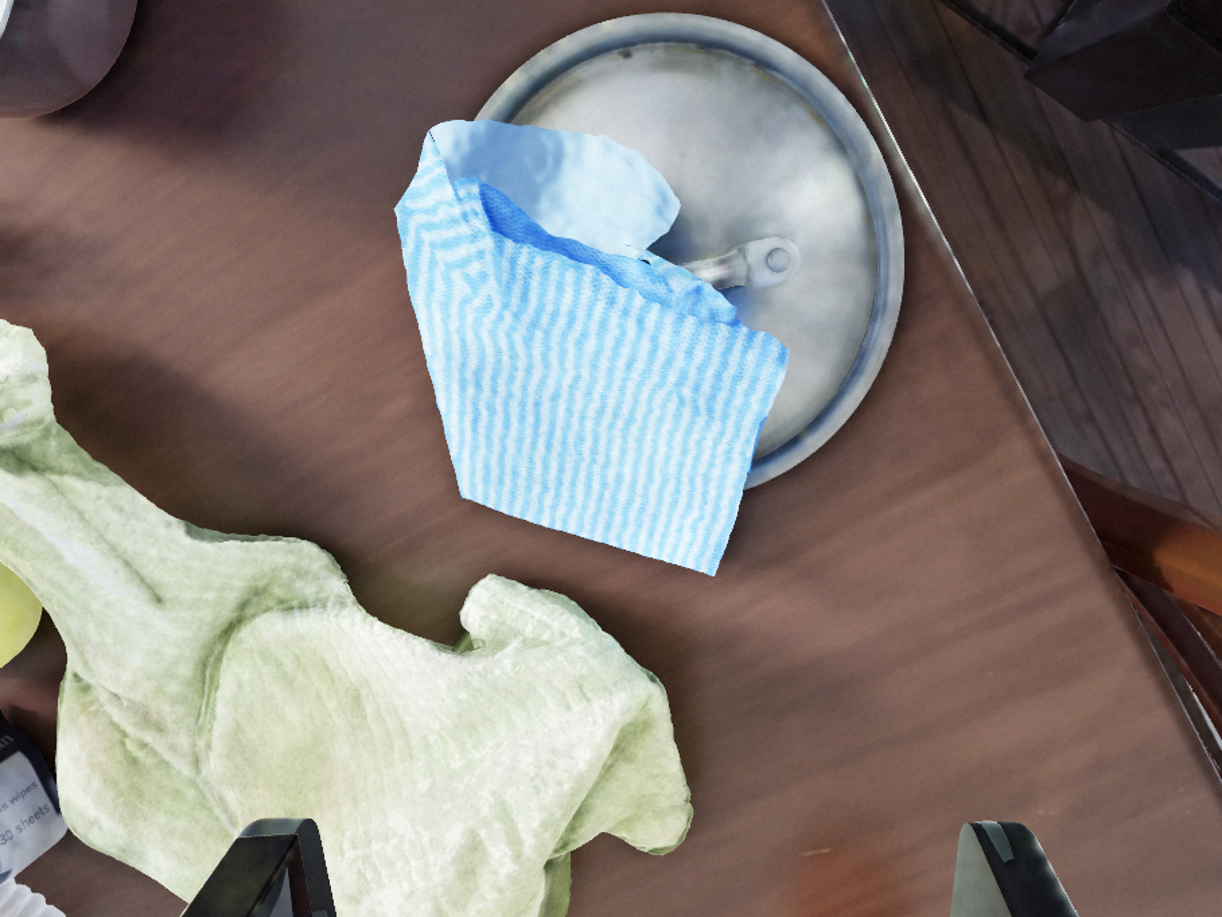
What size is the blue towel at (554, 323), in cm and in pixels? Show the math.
Real size ≈ 14.6 cm
Opposite edges: (408, 275), (775, 397)
Size in the image = √((775 − 408)² + (397 − 275)²) = 387 px
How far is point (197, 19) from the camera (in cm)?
35.8
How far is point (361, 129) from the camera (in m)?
0.365
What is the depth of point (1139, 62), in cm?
67.2
